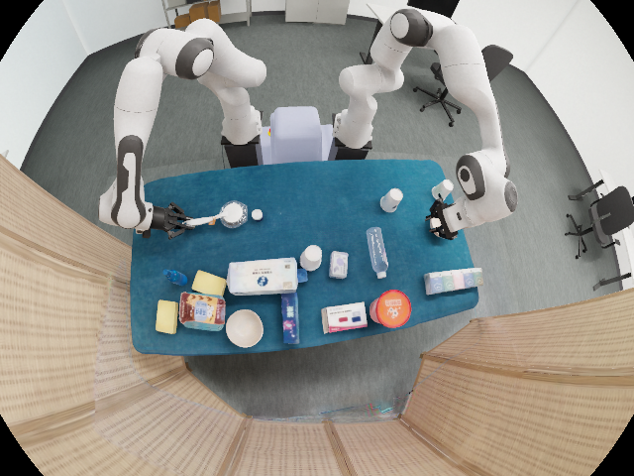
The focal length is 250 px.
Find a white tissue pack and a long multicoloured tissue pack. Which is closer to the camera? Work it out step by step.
White tissue pack: at (260, 272), depth ≈ 73.9 cm
Long multicoloured tissue pack: at (442, 282), depth ≈ 84.4 cm
Comparison: 73.9 < 84.4
Closer: white tissue pack
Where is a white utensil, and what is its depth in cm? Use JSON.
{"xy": [231, 219], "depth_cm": 80.8}
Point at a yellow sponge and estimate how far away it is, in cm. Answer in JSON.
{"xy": [211, 286], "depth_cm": 76.6}
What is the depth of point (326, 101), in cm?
215.8
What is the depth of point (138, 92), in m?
0.358
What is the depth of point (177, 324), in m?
0.735
